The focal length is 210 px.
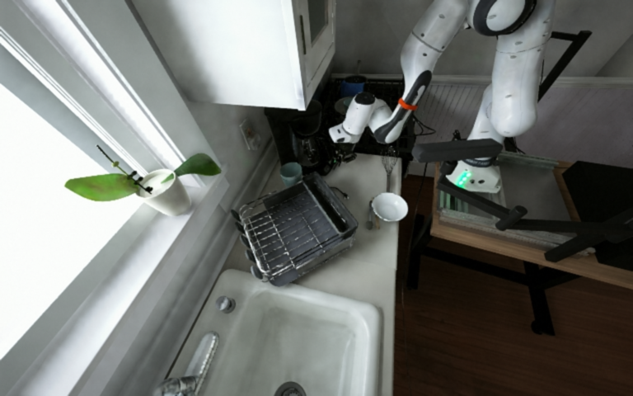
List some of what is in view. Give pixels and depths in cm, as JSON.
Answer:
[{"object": "glass coffee carafe", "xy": [306, 153], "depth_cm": 94.0}, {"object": "faucet", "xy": [194, 379], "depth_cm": 55.7}, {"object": "dish rack", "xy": [308, 233], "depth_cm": 78.9}, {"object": "potted orchid", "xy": [174, 193], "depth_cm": 53.0}]

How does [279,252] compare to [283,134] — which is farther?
[283,134]

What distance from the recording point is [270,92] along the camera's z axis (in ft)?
1.619

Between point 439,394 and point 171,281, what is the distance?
1503 mm

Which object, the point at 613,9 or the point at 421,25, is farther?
the point at 613,9

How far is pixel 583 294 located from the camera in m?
1.416

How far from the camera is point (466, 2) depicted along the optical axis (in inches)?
20.98

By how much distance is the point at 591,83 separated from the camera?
127.9 cm

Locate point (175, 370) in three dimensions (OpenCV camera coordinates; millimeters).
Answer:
(-388, 476, 582)

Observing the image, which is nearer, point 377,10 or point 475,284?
point 377,10

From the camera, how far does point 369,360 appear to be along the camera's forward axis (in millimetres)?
561

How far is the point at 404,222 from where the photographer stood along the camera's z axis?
1.847m

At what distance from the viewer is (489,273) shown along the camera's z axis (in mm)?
1438

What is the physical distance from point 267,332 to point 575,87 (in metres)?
2.233

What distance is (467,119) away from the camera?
1.640 metres

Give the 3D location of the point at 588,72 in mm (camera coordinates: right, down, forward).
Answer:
(1631, -753, 1264)

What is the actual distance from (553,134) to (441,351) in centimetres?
174.4

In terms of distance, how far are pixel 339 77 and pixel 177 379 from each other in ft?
6.049
